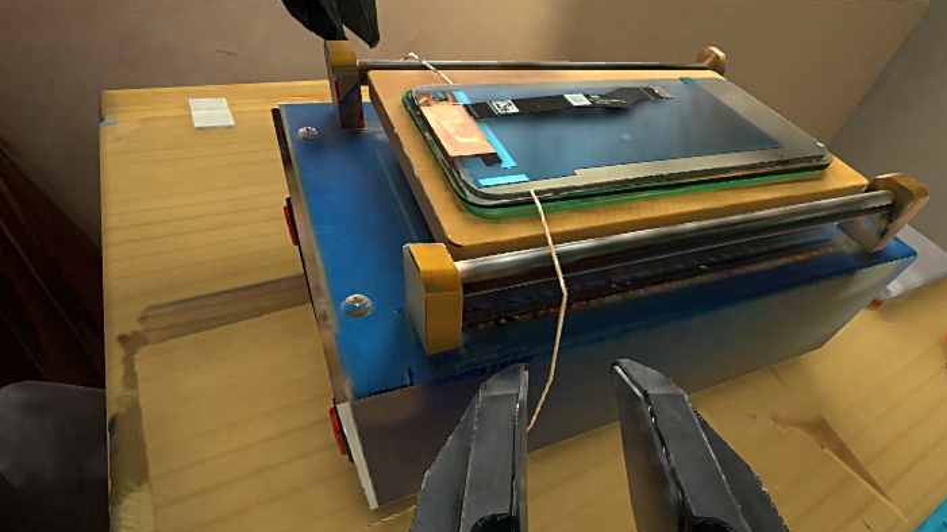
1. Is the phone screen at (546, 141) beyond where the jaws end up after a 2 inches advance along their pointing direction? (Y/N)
Y
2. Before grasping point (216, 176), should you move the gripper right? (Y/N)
N
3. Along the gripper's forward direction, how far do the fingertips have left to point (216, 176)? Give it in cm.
20.3
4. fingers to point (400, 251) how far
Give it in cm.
7.8
